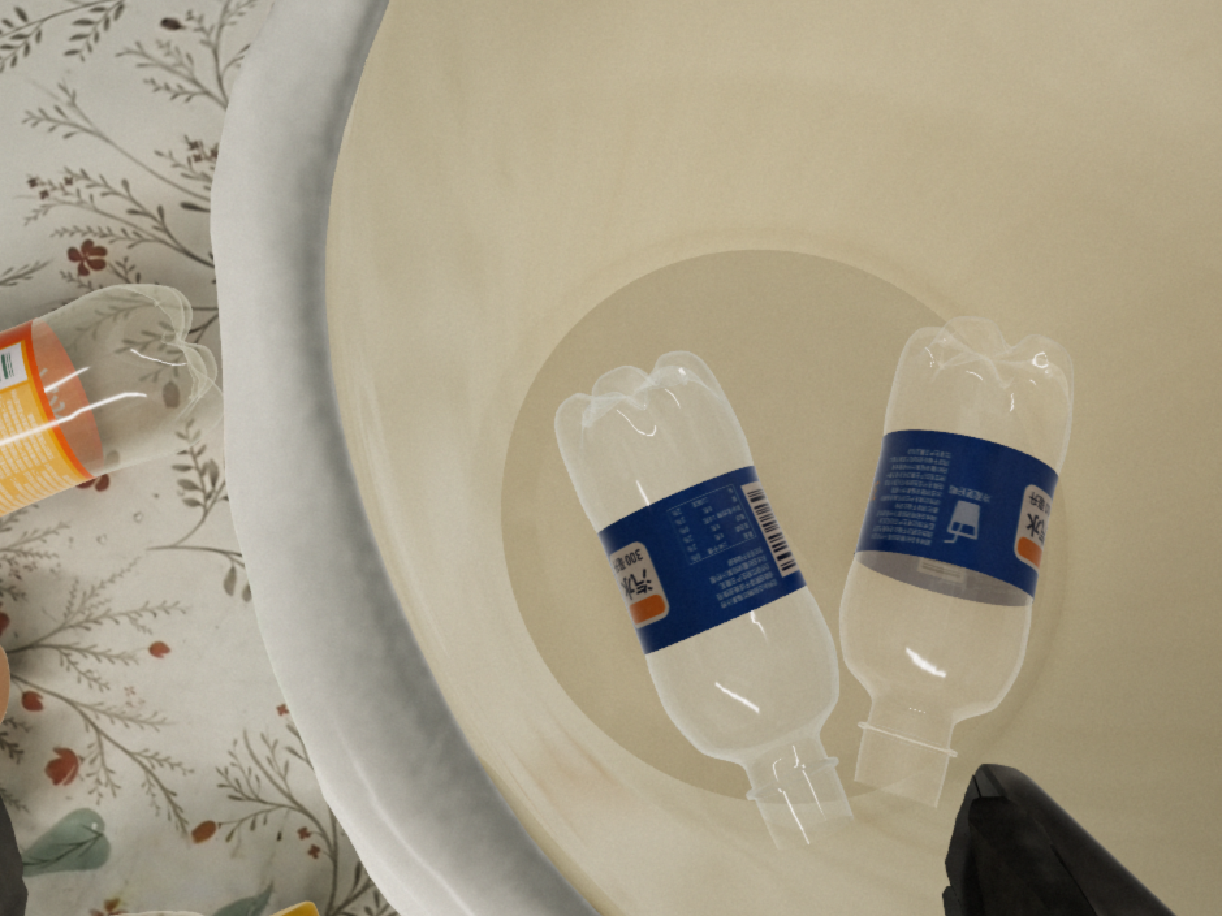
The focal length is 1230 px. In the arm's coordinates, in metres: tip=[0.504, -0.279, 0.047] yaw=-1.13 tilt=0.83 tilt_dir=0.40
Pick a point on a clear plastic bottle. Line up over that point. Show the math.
Clear plastic bottle: pixel (107, 409)
Where the gripper would land: (483, 793)
Gap right in the picture ≈ -0.125 m
Gap up in the picture ≈ 0.099 m
Picture right, in the arm's axes = (cos(yaw), sin(yaw)) = (cos(-1.13), sin(-1.13)) = (0.427, -0.904)
Picture up, in the arm's axes = (-sin(yaw), cos(yaw)) = (0.904, 0.427)
Move = gap right · picture right + gap up · picture up = -0.125 · (0.427, -0.904) + 0.099 · (0.904, 0.427) = (0.036, 0.155) m
New position = tip + move = (0.504, -0.279) + (0.036, 0.155) = (0.540, -0.124) m
Distance to move = √(0.036² + 0.155²) = 0.159 m
Lined up already (within 0.02 m)? 0.159 ≥ 0.02, so no
